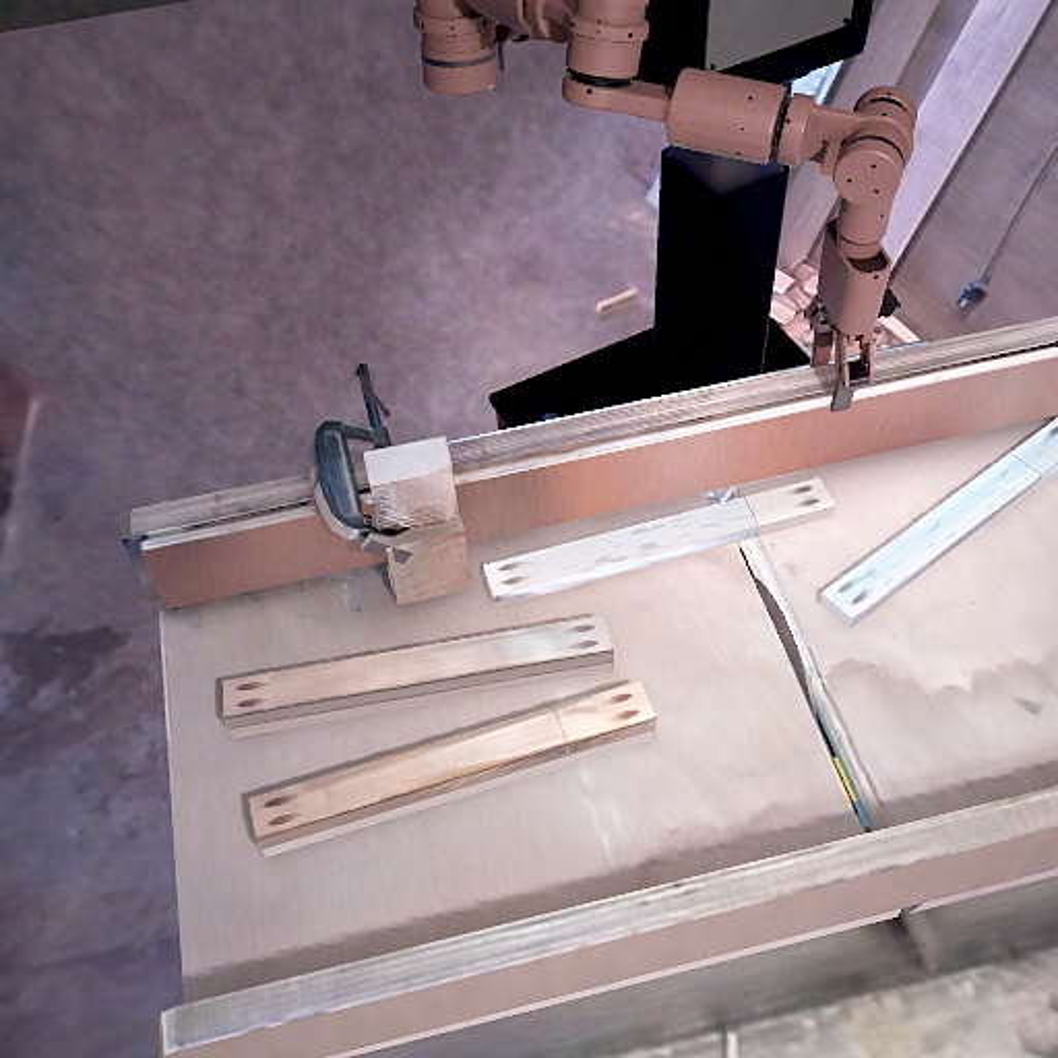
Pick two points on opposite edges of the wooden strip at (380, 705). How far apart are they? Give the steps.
Physical size ≈ 38.5 cm
Endpoints: (231, 732), (613, 665)
Size in the image = sqrt((613 - 231)^2 + (732 - 665)^2) = 388 px
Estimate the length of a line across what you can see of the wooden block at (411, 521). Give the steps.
Physical size ≈ 8.0 cm
Endpoints: (380, 528), (458, 513)
Size in the image = sqrt((458 - 380)^2 + (528 - 513)^2) = 79 px
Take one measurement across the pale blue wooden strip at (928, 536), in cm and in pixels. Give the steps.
Physical size ≈ 4.7 cm
Endpoints: (917, 522), (944, 557)
Size in the image = sqrt((944 - 917)^2 + (557 - 522)^2) = 44 px
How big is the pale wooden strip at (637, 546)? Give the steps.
Physical size ≈ 30.0 cm
Endpoints: (488, 586), (754, 515)
Size in the image = sqrt((754 - 488)^2 + (586 - 515)^2) = 275 px
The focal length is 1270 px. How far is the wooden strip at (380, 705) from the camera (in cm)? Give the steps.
Depth = focal length * physical size / size in the image = 1270 * 38.5 / 388 = 126.0 cm
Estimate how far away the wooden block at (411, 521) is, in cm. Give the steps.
Depth = focal length * physical size / size in the image = 1270 * 8.0 / 79 = 128.6 cm
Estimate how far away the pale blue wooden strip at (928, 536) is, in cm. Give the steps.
Depth = focal length * physical size / size in the image = 1270 * 4.7 / 44 = 135.7 cm
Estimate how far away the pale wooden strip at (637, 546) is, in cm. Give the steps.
Depth = focal length * physical size / size in the image = 1270 * 30.0 / 275 = 138.5 cm
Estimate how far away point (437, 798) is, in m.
1.200
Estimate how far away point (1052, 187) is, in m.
2.508
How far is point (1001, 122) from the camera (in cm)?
258.9
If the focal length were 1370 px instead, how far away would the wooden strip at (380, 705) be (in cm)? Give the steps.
Depth = focal length * physical size / size in the image = 1370 * 38.5 / 388 = 135.9 cm
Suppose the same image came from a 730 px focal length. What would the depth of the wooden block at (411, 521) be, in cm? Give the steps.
Depth = focal length * physical size / size in the image = 730 * 8.0 / 79 = 73.9 cm
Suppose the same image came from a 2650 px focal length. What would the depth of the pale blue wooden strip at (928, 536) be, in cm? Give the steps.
Depth = focal length * physical size / size in the image = 2650 * 4.7 / 44 = 283.1 cm
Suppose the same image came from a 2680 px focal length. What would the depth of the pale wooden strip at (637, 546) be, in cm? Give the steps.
Depth = focal length * physical size / size in the image = 2680 * 30.0 / 275 = 292.4 cm
